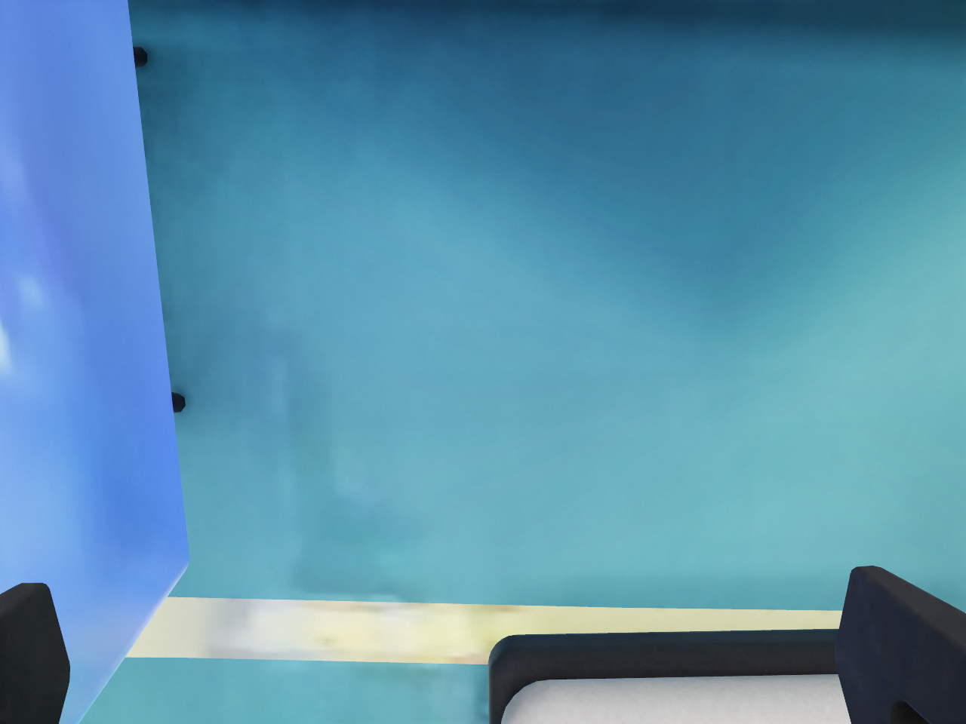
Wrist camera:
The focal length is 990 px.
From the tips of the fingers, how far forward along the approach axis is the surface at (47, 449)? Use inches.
10.8 in
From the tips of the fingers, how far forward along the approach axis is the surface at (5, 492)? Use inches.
9.1 in
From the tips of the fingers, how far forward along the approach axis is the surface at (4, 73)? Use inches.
13.4 in
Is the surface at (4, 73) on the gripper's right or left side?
Left
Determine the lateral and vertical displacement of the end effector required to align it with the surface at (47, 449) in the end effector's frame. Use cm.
Left by 17.8 cm, down by 15.2 cm
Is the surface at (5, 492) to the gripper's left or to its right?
Left
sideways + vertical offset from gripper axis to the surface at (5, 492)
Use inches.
Left by 6.9 in, down by 5.6 in
